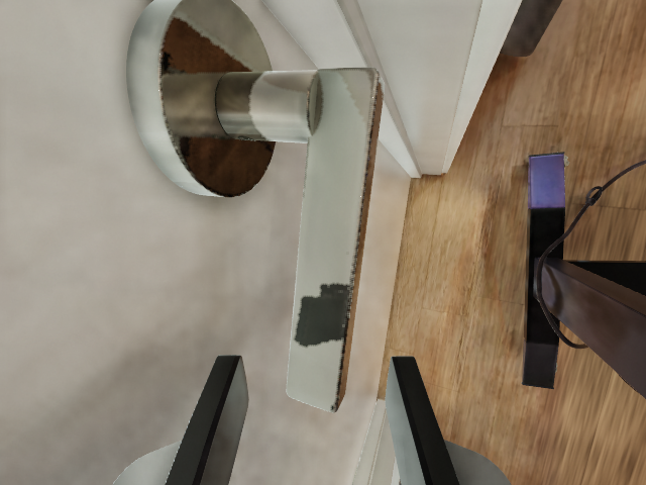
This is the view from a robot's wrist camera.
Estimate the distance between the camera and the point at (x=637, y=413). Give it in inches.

33.4

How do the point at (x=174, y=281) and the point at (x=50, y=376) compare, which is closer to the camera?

point at (x=50, y=376)

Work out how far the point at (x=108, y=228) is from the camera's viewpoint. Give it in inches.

3.5

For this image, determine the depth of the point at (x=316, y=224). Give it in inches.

4.1

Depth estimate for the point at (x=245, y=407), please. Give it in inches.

3.7

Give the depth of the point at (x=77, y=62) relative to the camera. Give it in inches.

2.9

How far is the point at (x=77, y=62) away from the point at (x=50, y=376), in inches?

3.2

